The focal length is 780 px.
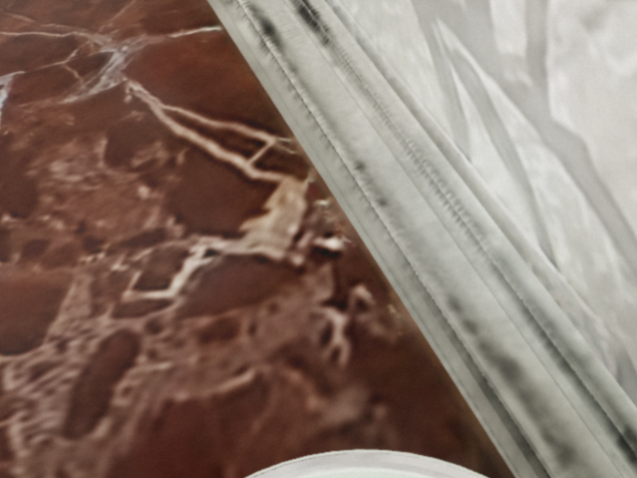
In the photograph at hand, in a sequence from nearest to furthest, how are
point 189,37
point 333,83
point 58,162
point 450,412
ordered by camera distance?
point 450,412, point 58,162, point 189,37, point 333,83

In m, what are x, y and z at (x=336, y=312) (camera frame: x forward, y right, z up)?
(0.254, 0.006, -0.024)

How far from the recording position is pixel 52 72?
33.3 cm

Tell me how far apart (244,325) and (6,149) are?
13.0 cm

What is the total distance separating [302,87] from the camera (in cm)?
37.4

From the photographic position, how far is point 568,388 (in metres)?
0.283

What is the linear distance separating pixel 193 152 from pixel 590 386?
0.170 metres

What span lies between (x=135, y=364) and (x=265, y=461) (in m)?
0.054

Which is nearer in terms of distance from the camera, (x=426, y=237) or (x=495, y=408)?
(x=495, y=408)

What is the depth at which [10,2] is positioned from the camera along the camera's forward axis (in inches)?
14.34

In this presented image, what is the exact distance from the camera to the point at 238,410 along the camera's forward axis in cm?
23.6

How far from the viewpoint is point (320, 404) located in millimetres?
235

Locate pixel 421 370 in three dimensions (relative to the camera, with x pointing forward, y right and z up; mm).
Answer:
(239, 32, -41)

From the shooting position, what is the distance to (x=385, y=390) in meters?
0.236

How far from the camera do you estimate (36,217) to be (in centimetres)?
28.7

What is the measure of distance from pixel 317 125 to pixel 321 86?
0.020 meters

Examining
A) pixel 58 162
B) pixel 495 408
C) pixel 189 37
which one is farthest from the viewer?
pixel 189 37

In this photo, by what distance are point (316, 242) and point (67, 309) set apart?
3.43 inches

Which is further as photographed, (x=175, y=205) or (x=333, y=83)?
(x=333, y=83)

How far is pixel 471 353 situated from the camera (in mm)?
285

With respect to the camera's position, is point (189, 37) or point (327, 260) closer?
point (327, 260)

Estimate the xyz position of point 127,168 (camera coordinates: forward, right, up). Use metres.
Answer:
(0.298, -0.073, 0.027)

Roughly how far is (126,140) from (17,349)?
3.71 inches
